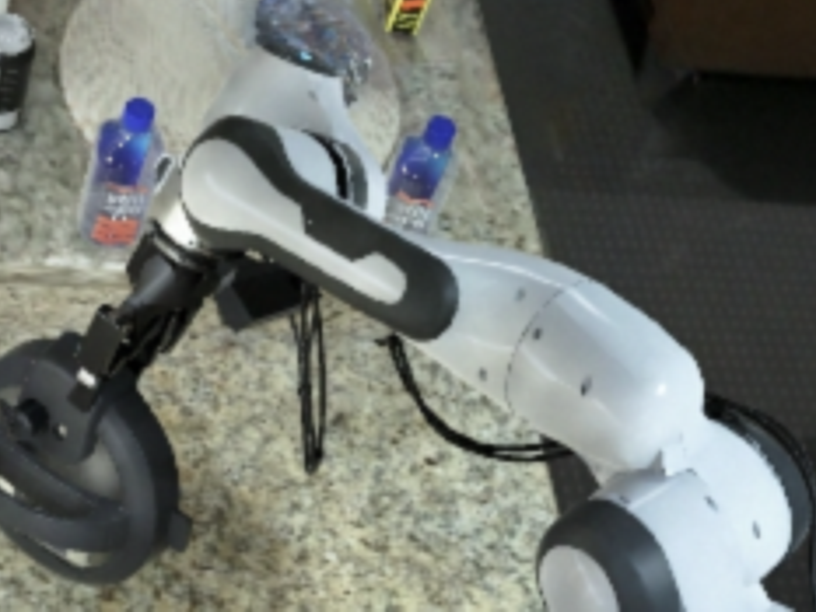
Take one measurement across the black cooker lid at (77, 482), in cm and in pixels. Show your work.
True size ≈ 22.5 cm
Endpoints: (10, 348), (126, 580)
Size in the image = sqrt((126 - 10)^2 + (580 - 348)^2) = 259 px
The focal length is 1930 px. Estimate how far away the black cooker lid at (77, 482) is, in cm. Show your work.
Depth = focal length * true size / size in the image = 1930 * 22.5 / 259 = 167.7 cm
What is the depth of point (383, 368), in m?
2.050
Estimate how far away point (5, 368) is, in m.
1.677
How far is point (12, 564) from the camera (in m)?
1.783
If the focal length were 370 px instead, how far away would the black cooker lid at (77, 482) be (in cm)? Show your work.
Depth = focal length * true size / size in the image = 370 * 22.5 / 259 = 32.1 cm
